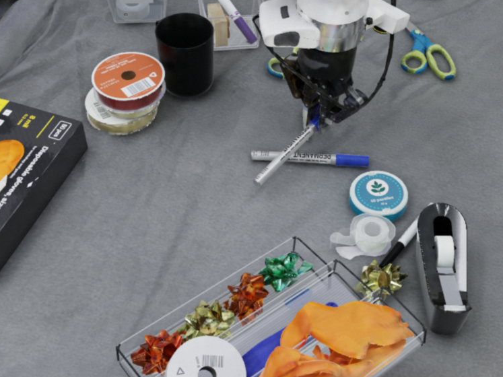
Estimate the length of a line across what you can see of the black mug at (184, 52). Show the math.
True size ≈ 12.4 cm
Edge pixels: (184, 12), (184, 97)
Apparent size = 97 − 12 = 85 px
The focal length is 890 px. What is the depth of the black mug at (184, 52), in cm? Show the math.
Distance from the camera = focal length × true size ÷ apparent size = 890 × 12.4 ÷ 85 = 129.8 cm
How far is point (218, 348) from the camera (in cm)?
94.0
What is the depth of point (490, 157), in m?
1.292
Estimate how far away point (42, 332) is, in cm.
102.6
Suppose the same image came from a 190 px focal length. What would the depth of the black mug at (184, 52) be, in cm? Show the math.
Distance from the camera = focal length × true size ÷ apparent size = 190 × 12.4 ÷ 85 = 27.7 cm
